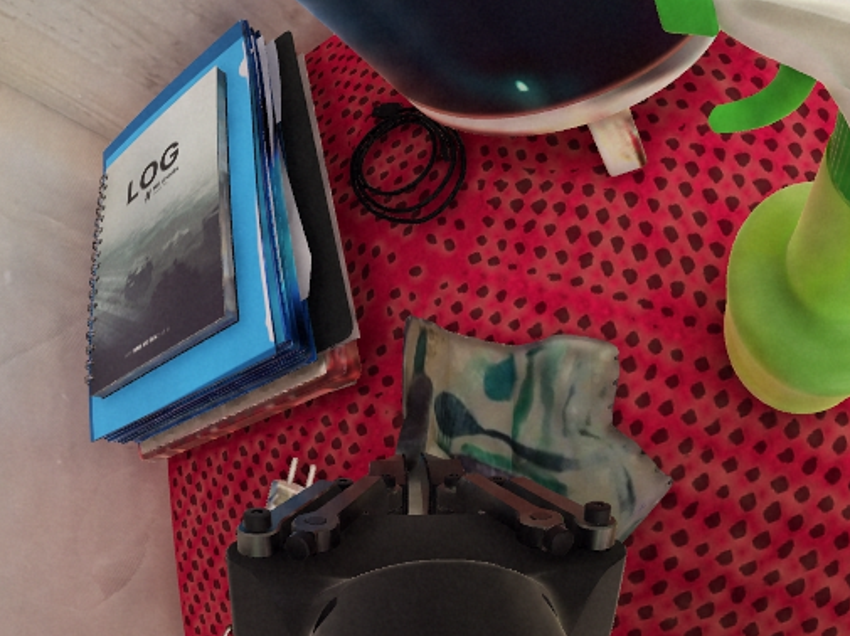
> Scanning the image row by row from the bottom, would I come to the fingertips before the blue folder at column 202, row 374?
Yes
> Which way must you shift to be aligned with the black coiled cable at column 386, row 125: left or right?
Left
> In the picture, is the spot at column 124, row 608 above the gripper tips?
No
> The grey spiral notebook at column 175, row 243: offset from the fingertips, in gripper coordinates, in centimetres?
15.9 cm left, 10.7 cm up, 13.7 cm forward
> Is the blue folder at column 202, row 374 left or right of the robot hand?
Left
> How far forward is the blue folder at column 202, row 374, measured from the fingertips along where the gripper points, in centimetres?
About 10.0 cm
